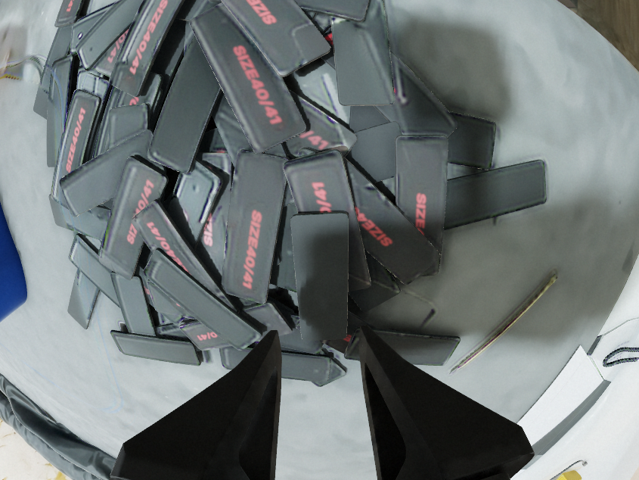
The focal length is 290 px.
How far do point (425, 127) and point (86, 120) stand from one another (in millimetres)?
168

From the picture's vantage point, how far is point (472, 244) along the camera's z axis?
0.134 metres

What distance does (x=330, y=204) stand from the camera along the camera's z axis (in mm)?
117

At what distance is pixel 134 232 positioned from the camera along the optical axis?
4.93 inches

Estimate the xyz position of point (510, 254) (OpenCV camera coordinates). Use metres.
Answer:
(0.103, 0.007, 0.135)

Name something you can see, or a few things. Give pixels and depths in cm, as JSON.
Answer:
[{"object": "black label", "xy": [324, 310], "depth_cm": 13.6}]

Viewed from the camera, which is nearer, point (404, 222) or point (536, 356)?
point (404, 222)

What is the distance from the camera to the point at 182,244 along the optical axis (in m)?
0.121

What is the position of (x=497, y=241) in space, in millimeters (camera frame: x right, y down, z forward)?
(92, 0, 133)

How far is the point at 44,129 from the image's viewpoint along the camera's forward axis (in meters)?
0.121

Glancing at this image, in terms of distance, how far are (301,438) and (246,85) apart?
0.805 feet

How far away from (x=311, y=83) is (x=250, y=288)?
3.76 inches

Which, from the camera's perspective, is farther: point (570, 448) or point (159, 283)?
point (570, 448)

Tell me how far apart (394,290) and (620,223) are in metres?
0.169

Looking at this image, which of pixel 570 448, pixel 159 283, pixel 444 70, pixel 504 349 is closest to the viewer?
pixel 444 70

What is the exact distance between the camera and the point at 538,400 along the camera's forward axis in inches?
6.97

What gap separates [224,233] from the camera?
5.04 inches

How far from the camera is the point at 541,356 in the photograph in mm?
161
